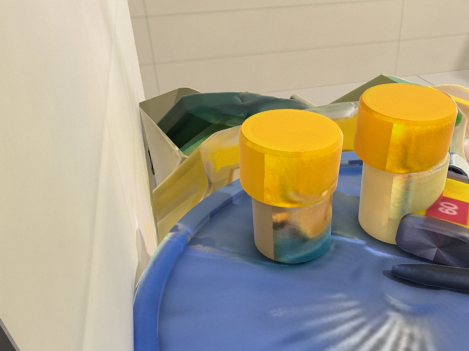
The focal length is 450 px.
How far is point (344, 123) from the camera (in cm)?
36.9
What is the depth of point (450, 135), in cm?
19.3
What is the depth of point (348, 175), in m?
0.27
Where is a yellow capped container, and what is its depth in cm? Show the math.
Position in the image: (398, 201)
Edges: (360, 193), (440, 199)
Size in pixels = √((440 − 360)² + (199 − 193)²) = 80 px
Physical size ≈ 3.7 cm
Depth = focal length × physical size / size in pixels = 450 × 3.7 / 80 = 20.8 cm
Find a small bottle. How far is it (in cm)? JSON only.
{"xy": [457, 237], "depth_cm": 19.3}
